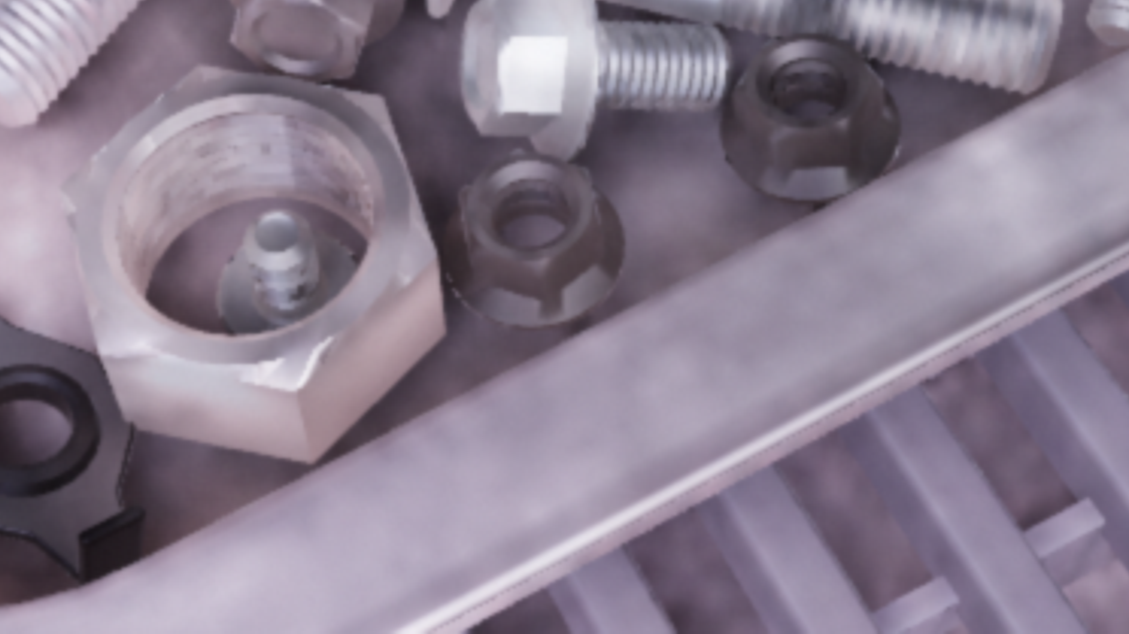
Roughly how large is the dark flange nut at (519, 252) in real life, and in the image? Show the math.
Real size ≈ 1.4 cm
Opposite edges: (459, 296), (601, 194)
Size in pixels = √((601 − 459)² + (296 − 194)²) = 175 px
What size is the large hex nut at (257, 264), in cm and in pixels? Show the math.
Real size ≈ 3.0 cm
Opposite edges: (208, 67), (307, 463)
Size in pixels = √((307 − 208)² + (463 − 67)²) = 408 px
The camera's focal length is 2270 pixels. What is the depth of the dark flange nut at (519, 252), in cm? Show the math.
Depth = focal length × real size / size in pixels = 2270 × 1.4 / 175 = 18.2 cm
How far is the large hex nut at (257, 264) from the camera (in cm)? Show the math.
Depth = focal length × real size / size in pixels = 2270 × 3.0 / 408 = 16.7 cm
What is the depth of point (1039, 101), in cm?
14.5
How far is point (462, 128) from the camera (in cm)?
18.3
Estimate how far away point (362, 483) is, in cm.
13.2
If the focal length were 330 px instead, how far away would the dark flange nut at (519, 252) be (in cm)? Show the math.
Depth = focal length × real size / size in pixels = 330 × 1.4 / 175 = 2.6 cm
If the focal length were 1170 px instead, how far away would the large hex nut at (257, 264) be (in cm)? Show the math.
Depth = focal length × real size / size in pixels = 1170 × 3.0 / 408 = 8.6 cm
